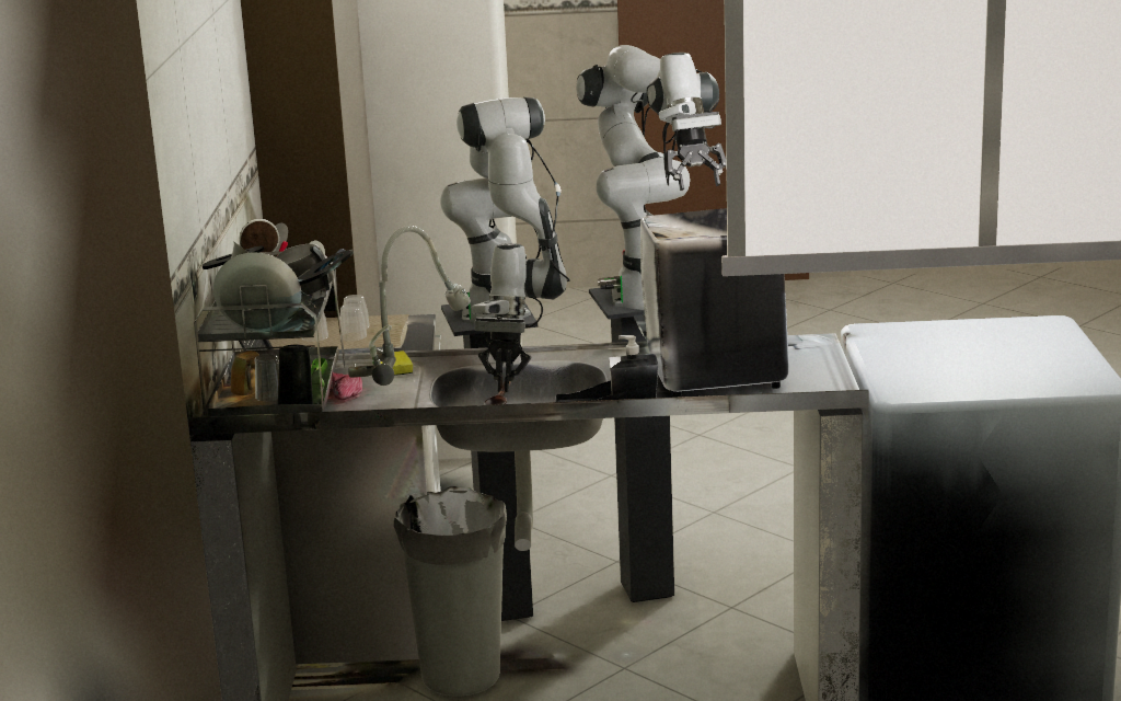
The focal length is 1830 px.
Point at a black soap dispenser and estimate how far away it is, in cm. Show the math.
Location: (628, 379)
Endpoints: (610, 375), (657, 367)
Size in pixels = sqrt((657 - 610)^2 + (375 - 367)^2) = 48 px
Actual size ≈ 10.9 cm
Distance from the camera = focal length * actual size / size in pixels = 1830 * 10.9 / 48 = 415.6 cm
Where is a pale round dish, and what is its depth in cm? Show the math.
Location: (243, 275)
Endpoints: (214, 280), (297, 277)
Size in pixels = sqrt((297 - 214)^2 + (280 - 277)^2) = 83 px
Actual size ≈ 18.8 cm
Distance from the camera = focal length * actual size / size in pixels = 1830 * 18.8 / 83 = 414.5 cm
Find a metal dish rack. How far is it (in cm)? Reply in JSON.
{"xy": [312, 311], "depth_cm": 436.4}
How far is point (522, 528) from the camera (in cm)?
434.9
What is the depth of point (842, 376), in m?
4.443
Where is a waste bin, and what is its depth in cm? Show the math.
Location: (462, 609)
Endpoints: (450, 486), (450, 695)
Size in pixels = 695 - 486 = 209 px
Actual size ≈ 55.1 cm
Distance from the camera = focal length * actual size / size in pixels = 1830 * 55.1 / 209 = 482.5 cm
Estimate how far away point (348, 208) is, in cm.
532.7
